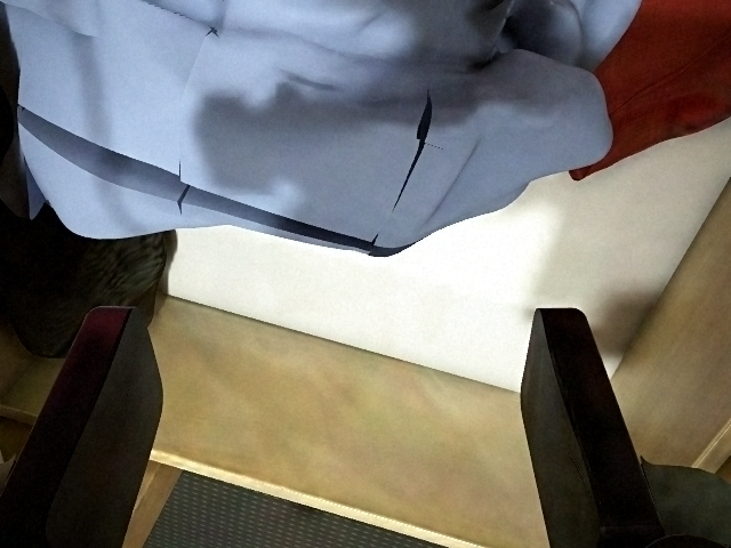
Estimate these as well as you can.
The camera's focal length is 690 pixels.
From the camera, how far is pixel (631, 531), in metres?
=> Around 0.072 m
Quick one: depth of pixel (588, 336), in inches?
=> Around 3.7 in
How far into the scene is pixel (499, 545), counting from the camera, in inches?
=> Around 17.1 in
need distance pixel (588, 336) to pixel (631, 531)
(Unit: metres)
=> Around 0.029 m
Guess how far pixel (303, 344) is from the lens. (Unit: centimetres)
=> Around 54.0 cm
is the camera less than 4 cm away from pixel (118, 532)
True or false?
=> False
